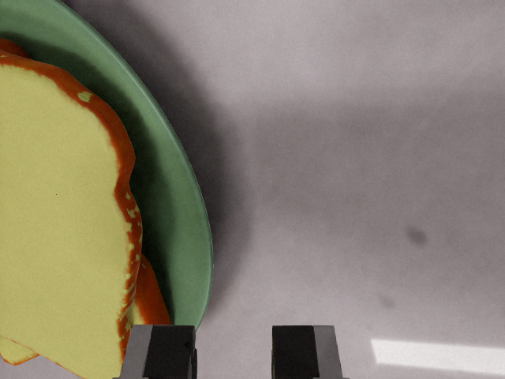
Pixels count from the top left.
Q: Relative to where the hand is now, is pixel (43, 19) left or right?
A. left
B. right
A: A.
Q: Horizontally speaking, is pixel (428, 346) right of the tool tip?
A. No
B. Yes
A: B.
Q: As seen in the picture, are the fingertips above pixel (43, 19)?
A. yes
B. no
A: B.
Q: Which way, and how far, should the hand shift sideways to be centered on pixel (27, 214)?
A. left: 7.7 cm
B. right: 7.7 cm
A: A.
